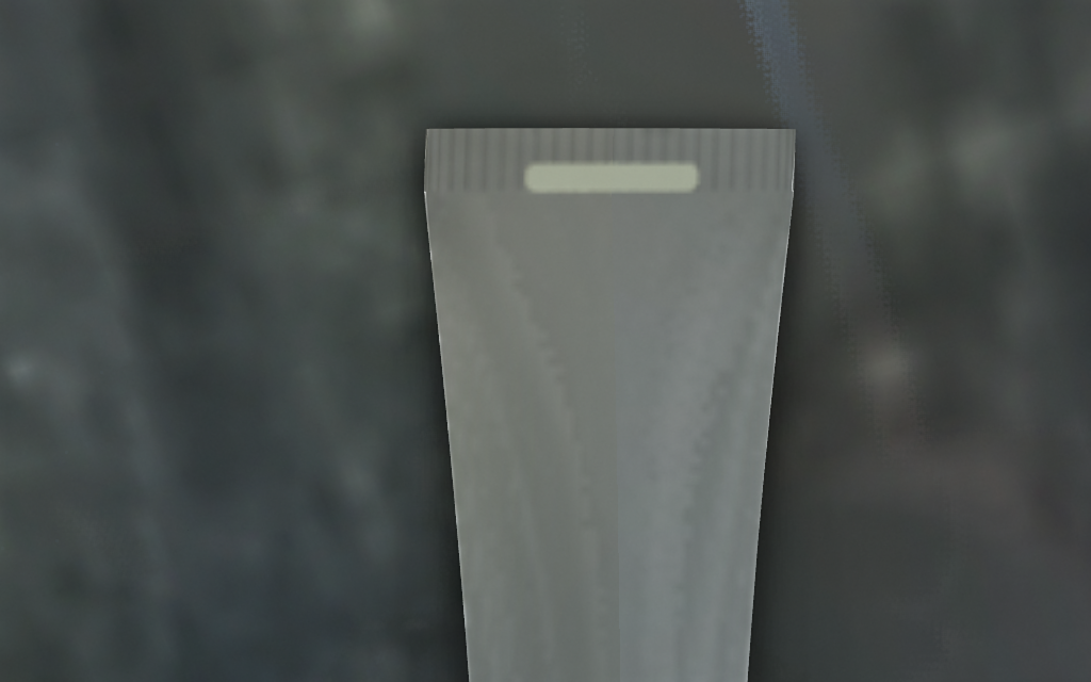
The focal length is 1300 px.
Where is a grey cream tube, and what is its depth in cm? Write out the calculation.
Pixel: (573, 326)
Opposite edges: (445, 404), (770, 404)
Apparent size = 770 - 445 = 325 px
Physical size ≈ 4.5 cm
Distance = focal length * physical size / apparent size = 1300 * 4.5 / 325 = 18.0 cm
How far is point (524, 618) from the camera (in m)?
0.174
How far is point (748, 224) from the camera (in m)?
0.184
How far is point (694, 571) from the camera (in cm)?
17.5
